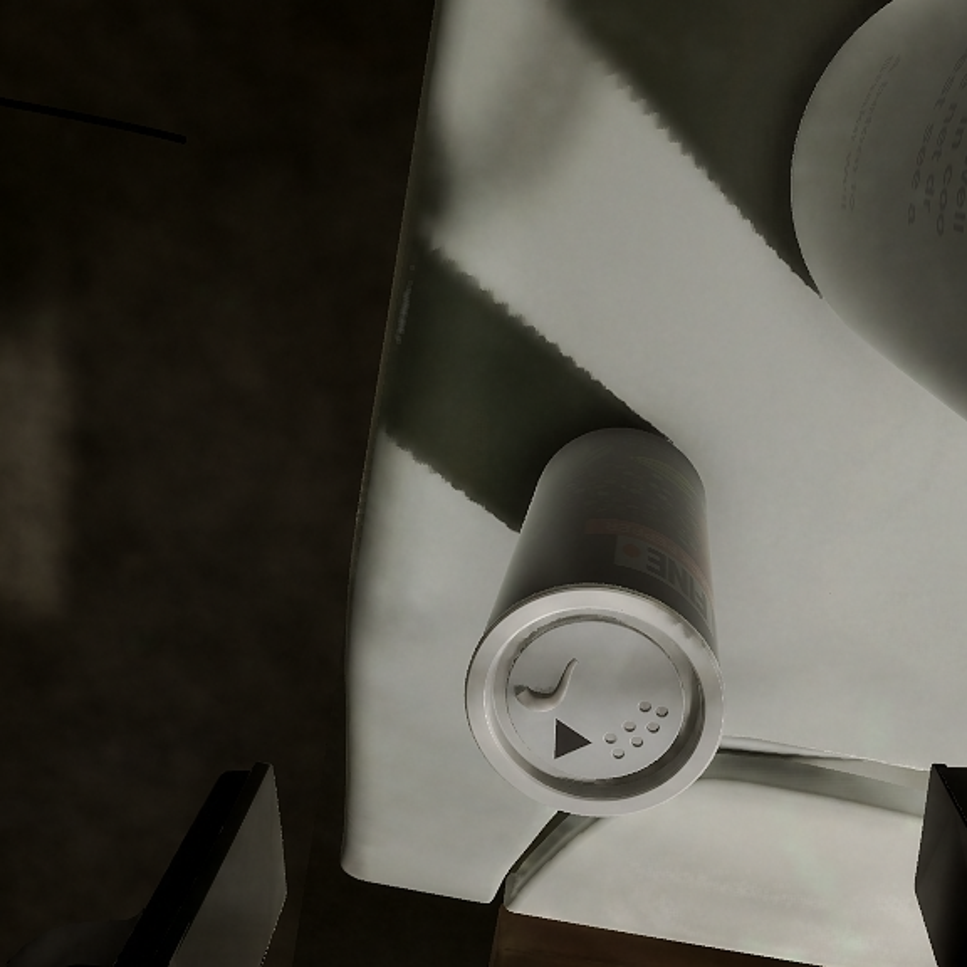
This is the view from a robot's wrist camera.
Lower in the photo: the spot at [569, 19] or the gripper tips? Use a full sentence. In the photo, the gripper tips appear lower than the spot at [569, 19].
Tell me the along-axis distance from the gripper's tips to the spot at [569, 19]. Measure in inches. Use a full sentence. The approach-axis offset between the TCP and the spot at [569, 19] is 4 in.
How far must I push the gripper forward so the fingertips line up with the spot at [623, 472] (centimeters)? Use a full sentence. The approach depth from the fingertips to the spot at [623, 472] is about 7 cm.
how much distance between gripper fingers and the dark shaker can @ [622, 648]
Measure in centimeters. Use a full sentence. Measured at the fingertips, my distance to the dark shaker can @ [622, 648] is 2 cm.
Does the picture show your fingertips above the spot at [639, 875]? Yes.
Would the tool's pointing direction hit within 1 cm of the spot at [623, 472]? No
